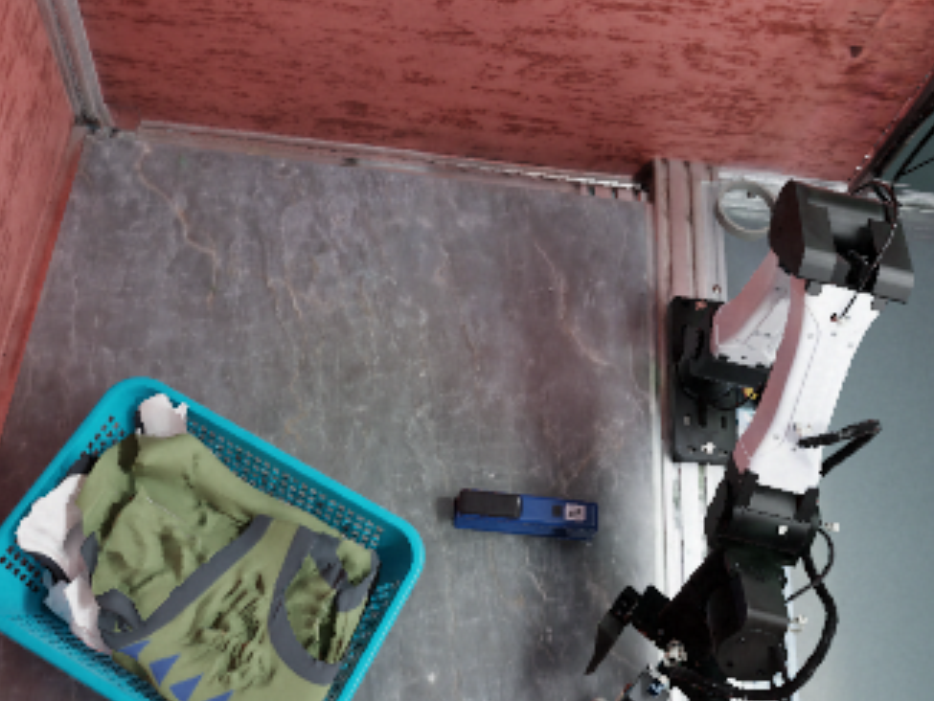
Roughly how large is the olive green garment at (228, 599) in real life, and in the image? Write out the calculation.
True size: about 28.7 cm
Edge pixels: (75, 501), (338, 670)
Size in the image = sqrt((338 - 75)^2 + (670 - 501)^2) = 313 px
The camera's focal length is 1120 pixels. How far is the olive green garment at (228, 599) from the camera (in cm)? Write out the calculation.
Distance from the camera = focal length * true size / size in the image = 1120 * 28.7 / 313 = 102.7 cm
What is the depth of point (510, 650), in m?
1.123
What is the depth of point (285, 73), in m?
1.354
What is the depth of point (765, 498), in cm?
93.6
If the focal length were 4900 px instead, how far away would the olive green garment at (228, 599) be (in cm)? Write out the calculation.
Distance from the camera = focal length * true size / size in the image = 4900 * 28.7 / 313 = 449.3 cm
